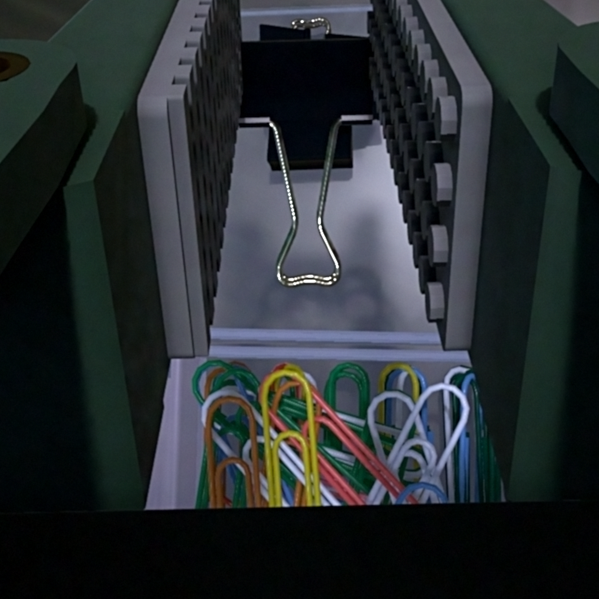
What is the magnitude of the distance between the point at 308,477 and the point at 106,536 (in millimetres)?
146

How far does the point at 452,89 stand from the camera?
0.060m

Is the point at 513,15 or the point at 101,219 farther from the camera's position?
the point at 513,15

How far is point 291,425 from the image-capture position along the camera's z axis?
0.175 m

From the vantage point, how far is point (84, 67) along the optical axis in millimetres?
59

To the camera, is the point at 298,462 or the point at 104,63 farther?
the point at 298,462

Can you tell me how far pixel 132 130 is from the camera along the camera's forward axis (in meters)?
0.055

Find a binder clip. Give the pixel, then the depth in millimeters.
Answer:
[308,73], 119 millimeters

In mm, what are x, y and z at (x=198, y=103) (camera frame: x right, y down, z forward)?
(-8, -15, 66)

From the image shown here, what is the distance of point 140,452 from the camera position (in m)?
0.056

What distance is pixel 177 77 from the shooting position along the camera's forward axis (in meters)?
0.060

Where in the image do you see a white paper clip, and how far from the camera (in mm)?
(420, 400), 171 mm

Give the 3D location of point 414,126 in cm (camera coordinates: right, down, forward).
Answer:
(1.0, -1.5, 7.3)

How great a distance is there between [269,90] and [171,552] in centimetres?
10.2

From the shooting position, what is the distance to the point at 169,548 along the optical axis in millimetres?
25

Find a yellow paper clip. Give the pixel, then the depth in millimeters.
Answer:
(264, 403), 171 millimeters

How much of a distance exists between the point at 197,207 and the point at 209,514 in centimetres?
4.1

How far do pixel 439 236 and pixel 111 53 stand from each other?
1.08 inches

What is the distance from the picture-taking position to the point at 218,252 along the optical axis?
0.079 metres

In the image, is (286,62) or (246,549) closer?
(246,549)
